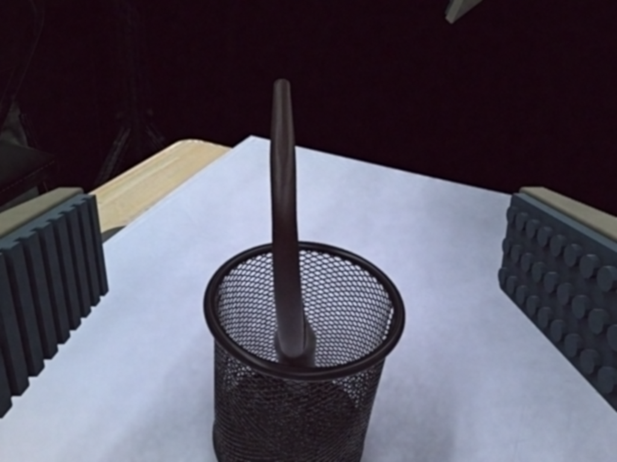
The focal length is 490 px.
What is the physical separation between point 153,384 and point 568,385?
10.41 inches

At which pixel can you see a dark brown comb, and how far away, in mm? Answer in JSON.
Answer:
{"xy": [300, 333], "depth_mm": 132}

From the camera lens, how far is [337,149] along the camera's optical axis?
137.2 centimetres

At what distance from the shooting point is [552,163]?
4.061 ft

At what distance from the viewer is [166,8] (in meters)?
1.441

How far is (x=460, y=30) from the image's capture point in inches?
45.75

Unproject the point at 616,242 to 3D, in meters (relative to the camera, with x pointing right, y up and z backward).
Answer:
(0.040, -0.002, -0.063)

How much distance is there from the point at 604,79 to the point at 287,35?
0.784 meters

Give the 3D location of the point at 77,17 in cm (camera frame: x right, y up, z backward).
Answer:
(-62.8, 58.3, -132.7)

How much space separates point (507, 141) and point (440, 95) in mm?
205

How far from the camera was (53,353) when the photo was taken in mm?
71

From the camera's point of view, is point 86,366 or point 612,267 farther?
point 86,366

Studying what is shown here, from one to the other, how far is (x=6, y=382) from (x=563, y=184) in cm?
137.9

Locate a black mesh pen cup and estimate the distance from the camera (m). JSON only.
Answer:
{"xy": [319, 420], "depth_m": 0.278}

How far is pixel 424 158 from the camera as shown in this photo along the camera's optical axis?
4.267 feet

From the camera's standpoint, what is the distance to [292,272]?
10.8 cm

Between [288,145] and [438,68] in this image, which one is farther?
[438,68]

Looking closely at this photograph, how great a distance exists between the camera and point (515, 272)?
0.088m

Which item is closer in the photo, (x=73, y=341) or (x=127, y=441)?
(x=127, y=441)
